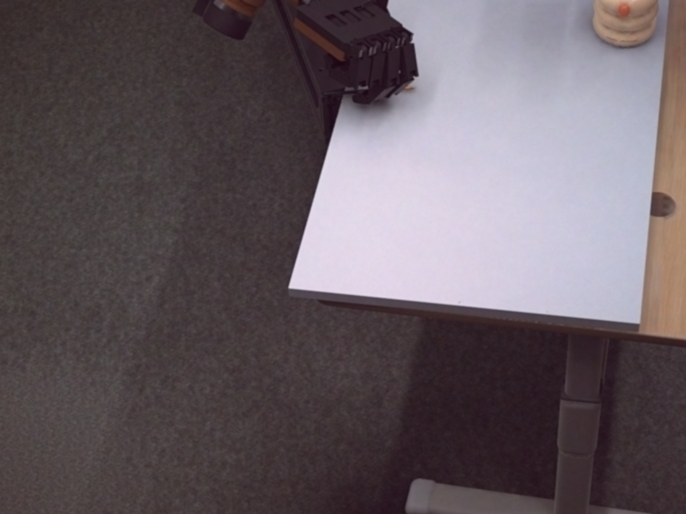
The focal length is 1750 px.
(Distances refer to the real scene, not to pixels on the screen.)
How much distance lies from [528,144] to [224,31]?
53.5 centimetres

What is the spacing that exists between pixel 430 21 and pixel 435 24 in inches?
0.46

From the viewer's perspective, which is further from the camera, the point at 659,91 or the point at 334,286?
the point at 659,91

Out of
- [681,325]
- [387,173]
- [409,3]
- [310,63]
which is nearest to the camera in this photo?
[681,325]

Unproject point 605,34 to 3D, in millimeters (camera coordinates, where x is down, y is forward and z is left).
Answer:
(-362, 2837, -426)

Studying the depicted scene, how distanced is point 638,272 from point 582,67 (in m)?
0.441

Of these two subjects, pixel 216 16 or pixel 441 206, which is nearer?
pixel 441 206

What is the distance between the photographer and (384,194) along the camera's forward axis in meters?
2.653

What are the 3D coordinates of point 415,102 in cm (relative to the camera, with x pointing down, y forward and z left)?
(-24.6, 278.2, -11.5)

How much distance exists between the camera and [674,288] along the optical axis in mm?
2529

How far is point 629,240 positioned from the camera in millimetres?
2567

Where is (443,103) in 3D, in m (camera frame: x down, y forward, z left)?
(-0.244, 2.778, -0.159)

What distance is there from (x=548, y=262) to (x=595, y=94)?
365 mm

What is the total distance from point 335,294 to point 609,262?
40.1 cm

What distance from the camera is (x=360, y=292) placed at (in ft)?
8.287

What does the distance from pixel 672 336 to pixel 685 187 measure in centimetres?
29.3

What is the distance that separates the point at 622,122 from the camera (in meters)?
2.730

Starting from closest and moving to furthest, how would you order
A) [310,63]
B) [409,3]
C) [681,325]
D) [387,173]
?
[681,325], [387,173], [409,3], [310,63]

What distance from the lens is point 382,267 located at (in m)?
2.556

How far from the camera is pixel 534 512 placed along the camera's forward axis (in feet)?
9.767

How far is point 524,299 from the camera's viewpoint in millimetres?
2503

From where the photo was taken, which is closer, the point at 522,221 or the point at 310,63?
the point at 522,221

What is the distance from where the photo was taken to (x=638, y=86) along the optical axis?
2.782 meters
